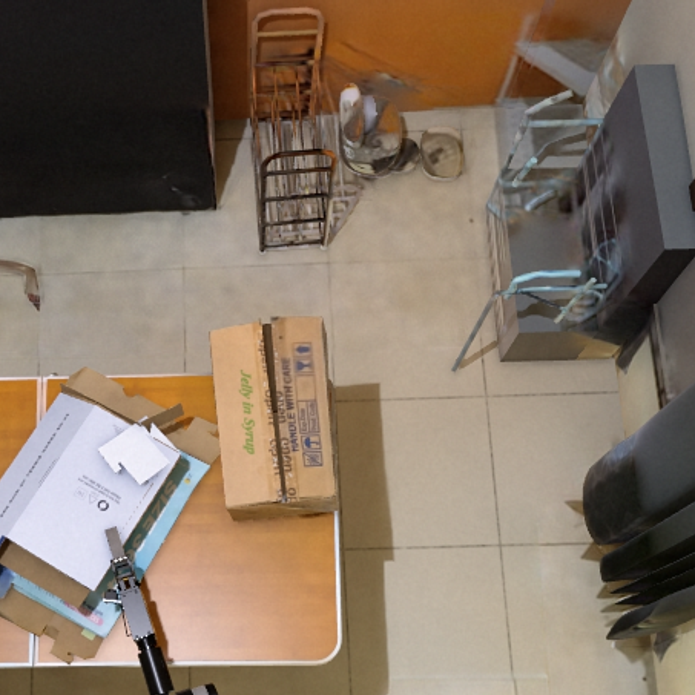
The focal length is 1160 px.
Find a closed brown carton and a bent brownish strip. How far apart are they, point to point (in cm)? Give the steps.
Closed brown carton: pixel (252, 415), depth ≈ 221.0 cm
Bent brownish strip: pixel (34, 296), depth ≈ 324.2 cm
Gap across the image ≈ 65.5 cm
Depth gap = 324.2 − 221.0 = 103.2 cm
Total distance = √(gap across the image² + depth gap²) = √(65.5² + 103.2²) = 122.2 cm
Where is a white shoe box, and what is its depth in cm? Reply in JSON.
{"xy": [29, 511], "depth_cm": 223.1}
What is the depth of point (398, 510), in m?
3.029
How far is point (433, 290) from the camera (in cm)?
319.7
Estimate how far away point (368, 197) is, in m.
3.288
